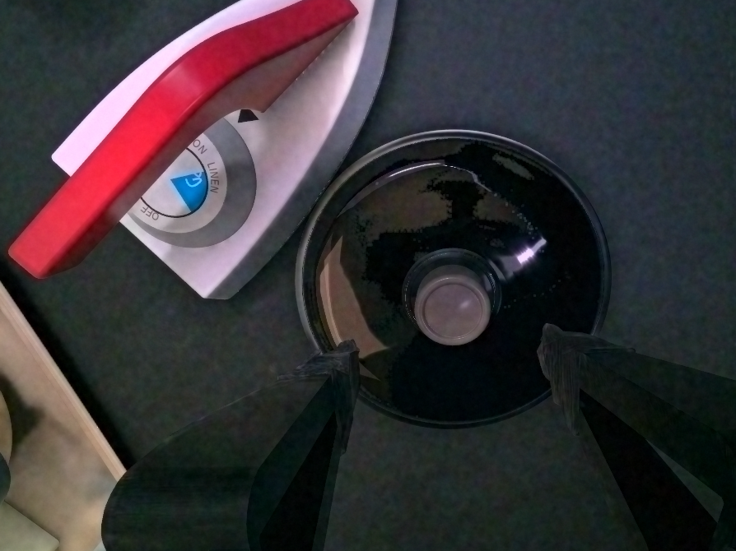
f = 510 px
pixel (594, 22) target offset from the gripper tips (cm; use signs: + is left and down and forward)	(-5.3, -8.2, +6.9)
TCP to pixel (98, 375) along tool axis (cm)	5.6
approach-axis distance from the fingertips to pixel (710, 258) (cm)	5.0
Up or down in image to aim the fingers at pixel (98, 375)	down
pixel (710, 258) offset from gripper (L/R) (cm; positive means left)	-10.5
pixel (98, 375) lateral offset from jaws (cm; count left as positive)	+14.4
